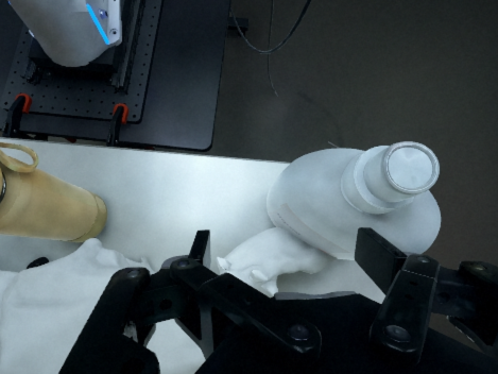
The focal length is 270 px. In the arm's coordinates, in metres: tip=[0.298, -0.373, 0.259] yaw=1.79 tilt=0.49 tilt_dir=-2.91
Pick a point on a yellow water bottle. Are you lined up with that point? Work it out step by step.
Yellow water bottle: at (79, 216)
Where the gripper would land: (255, 246)
Gap right in the picture ≈ -0.264 m
Gap up in the picture ≈ 0.049 m
Picture right, in the arm's axes = (cos(yaw), sin(yaw)) = (cos(1.79), sin(1.79)) = (-0.217, 0.976)
Picture up, in the arm's axes = (-sin(yaw), cos(yaw)) = (-0.976, -0.217)
Move = gap right × picture right + gap up × picture up = -0.264 × (-0.217, 0.976) + 0.049 × (-0.976, -0.217) = (0.009, -0.268) m
Target = tip + move = (0.298, -0.373) + (0.009, -0.268) = (0.307, -0.641) m
Length of the move = √(0.009² + (-0.268)²) = 0.268 m
Lined up (within 0.02 m)? 0.268 ≥ 0.02, so no
